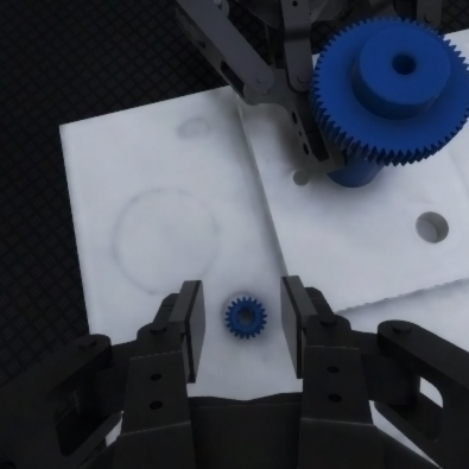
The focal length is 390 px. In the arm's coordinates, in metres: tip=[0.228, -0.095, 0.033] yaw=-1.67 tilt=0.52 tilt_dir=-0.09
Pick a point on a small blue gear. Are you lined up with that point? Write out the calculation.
Small blue gear: pixel (238, 330)
Where the gripper would land: (243, 316)
Gap right in the picture ≈ -0.003 m
Gap up in the picture ≈ -0.007 m
Picture right, in the arm's axes = (cos(yaw), sin(yaw)) = (cos(-1.67), sin(-1.67)) = (-0.099, -0.995)
Picture up, in the arm's axes = (-sin(yaw), cos(yaw)) = (0.995, -0.099)
Move = gap right × picture right + gap up × picture up = -0.003 × (-0.099, -0.995) + (-0.007) × (0.995, -0.099) = (-0.007, 0.004) m
Target = tip + move = (0.228, -0.095) + (-0.007, 0.004) = (0.221, -0.091) m
Length of the move = √((-0.007)² + 0.004²) = 0.008 m
Lined up (within 0.02 m)? 0.008 < 0.02, so yes
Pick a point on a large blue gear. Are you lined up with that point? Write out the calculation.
Large blue gear: pixel (386, 102)
Where the gripper would land: (243, 316)
Gap right in the picture ≈ 0.056 m
Gap up in the picture ≈ 0.068 m
Picture right, in the arm's axes = (cos(yaw), sin(yaw)) = (cos(-1.67), sin(-1.67)) = (-0.099, -0.995)
Picture up, in the arm's axes = (-sin(yaw), cos(yaw)) = (0.995, -0.099)
Move = gap right × picture right + gap up × picture up = 0.056 × (-0.099, -0.995) + 0.068 × (0.995, -0.099) = (0.062, -0.062) m
Target = tip + move = (0.228, -0.095) + (0.062, -0.062) = (0.290, -0.157) m
Length of the move = √(0.062² + (-0.062)²) = 0.088 m
Lined up (within 0.02 m)? 0.088 ≥ 0.02, so no
